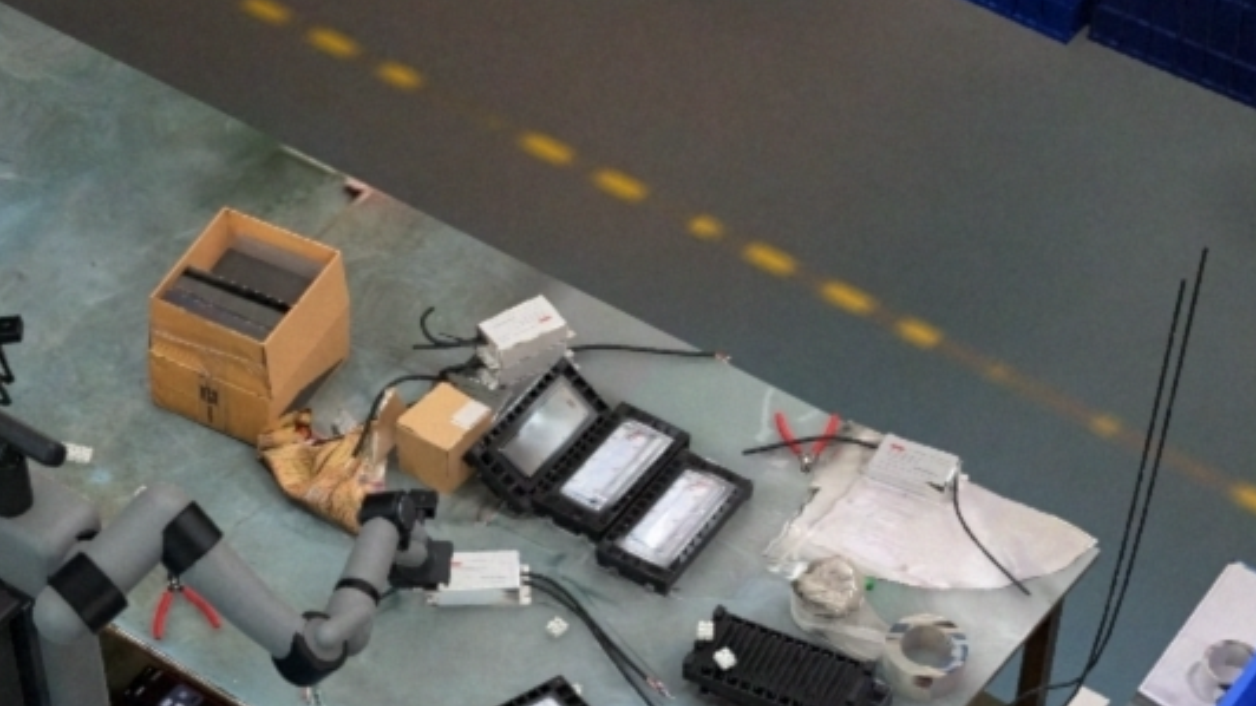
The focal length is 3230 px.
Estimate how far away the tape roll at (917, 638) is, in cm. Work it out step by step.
Actual span ≈ 11.6 cm
Opposite edges: (885, 654), (965, 659)
Span in pixels = √((965 − 885)² + (659 − 654)²) = 80 px
Depth = focal length × actual span / span in pixels = 3230 × 11.6 / 80 = 468.4 cm
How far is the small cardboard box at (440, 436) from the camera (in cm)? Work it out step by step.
Actual span ≈ 15.0 cm
Opposite edges: (415, 479), (466, 394)
Span in pixels = √((466 − 415)² + (479 − 394)²) = 99 px
Depth = focal length × actual span / span in pixels = 3230 × 15.0 / 99 = 489.4 cm
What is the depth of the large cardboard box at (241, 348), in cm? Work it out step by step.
Actual span ≈ 32.3 cm
Opposite edges: (211, 427), (286, 231)
Span in pixels = √((286 − 211)² + (427 − 231)²) = 210 px
Depth = focal length × actual span / span in pixels = 3230 × 32.3 / 210 = 496.8 cm
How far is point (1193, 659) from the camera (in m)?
4.74
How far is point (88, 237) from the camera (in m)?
5.29
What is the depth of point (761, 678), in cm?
461.2
